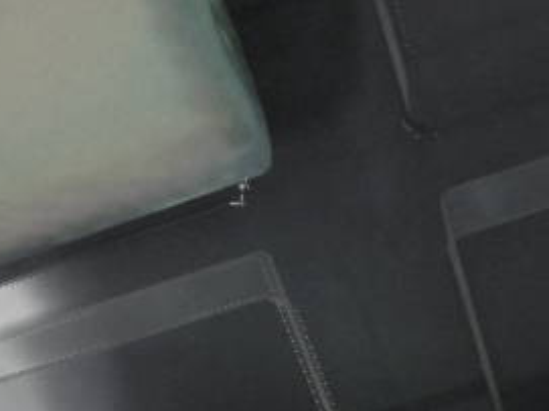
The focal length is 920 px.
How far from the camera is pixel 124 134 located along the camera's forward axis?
0.081 metres

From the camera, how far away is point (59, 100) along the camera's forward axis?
7.8 centimetres

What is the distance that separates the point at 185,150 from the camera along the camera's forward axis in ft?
0.278

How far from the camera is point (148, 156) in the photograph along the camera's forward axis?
84 mm

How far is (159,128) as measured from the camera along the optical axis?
81mm

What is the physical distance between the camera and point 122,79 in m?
0.077

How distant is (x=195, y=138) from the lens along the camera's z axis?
0.084 m
